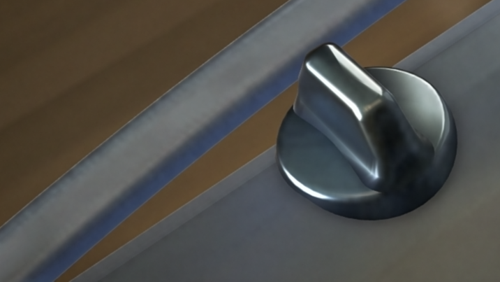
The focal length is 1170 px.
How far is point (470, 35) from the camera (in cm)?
30.2
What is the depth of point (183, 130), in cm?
35.7
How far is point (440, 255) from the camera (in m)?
0.267
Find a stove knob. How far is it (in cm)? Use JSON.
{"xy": [406, 131], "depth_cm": 26.6}
